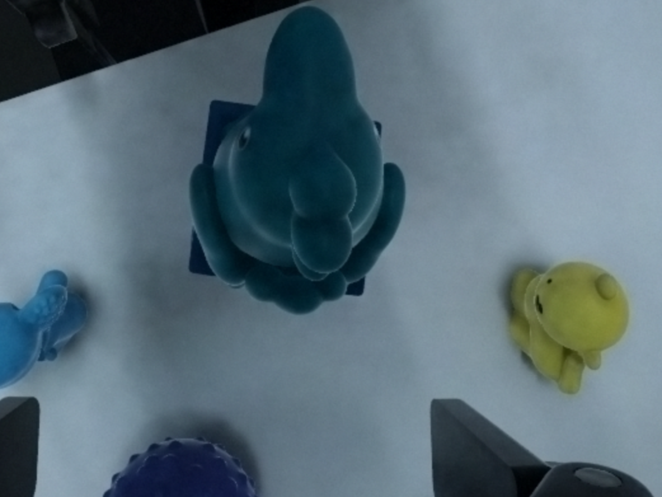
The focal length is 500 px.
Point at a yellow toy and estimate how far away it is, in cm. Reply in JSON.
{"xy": [553, 320], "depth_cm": 24.8}
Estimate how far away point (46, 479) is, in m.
0.299
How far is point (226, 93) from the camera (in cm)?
32.3
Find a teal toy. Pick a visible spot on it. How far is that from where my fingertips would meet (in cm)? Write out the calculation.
Where the fingertips would meet: pixel (236, 422), depth: about 12.1 cm
Teal toy: pixel (315, 176), depth: about 8.5 cm
Ahead = object depth - fingertip depth = 8.5 - 12.1 = -3.6 cm
Right of the fingertips: about 1.5 cm
Down from the fingertips: about -5.8 cm
Total distance = sqrt(ahead^2 + right^2 + down^2) = sqrt((-3.6)^2 + 1.5^2 + (-5.8)^2) = 7.0 cm
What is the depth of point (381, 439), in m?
0.302
